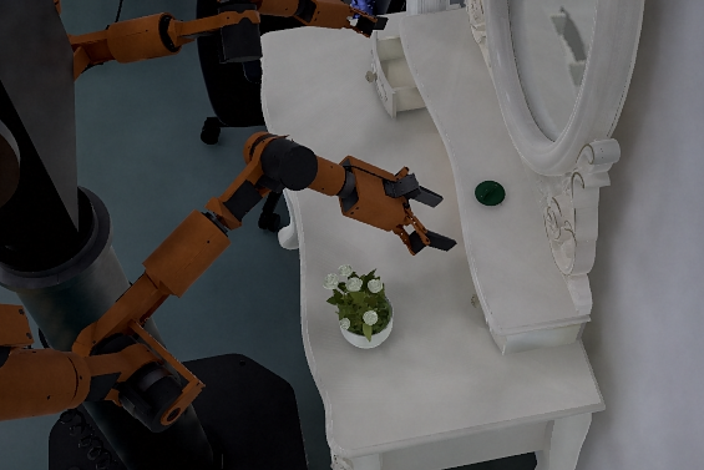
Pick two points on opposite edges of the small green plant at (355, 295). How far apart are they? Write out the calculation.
Actual size ≈ 15.1 cm
Opposite edges: (343, 265), (377, 345)
Apparent size = √((377 - 343)² + (345 - 265)²) = 87 px
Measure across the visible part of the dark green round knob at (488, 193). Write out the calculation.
Actual size ≈ 5.4 cm
Opposite edges: (475, 193), (505, 193)
Apparent size = 505 - 475 = 30 px
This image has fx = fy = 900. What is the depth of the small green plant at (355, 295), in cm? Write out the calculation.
Depth = focal length × actual size / apparent size = 900 × 15.1 / 87 = 156.2 cm
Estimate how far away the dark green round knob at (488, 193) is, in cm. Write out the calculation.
Depth = focal length × actual size / apparent size = 900 × 5.4 / 30 = 162.0 cm
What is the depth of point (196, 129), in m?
2.825
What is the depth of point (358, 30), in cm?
145.6
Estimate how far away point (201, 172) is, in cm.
273.2
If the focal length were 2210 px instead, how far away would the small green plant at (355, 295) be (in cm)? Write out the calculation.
Depth = focal length × actual size / apparent size = 2210 × 15.1 / 87 = 383.6 cm
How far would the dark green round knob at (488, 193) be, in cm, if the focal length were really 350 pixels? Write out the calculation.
Depth = focal length × actual size / apparent size = 350 × 5.4 / 30 = 63.0 cm
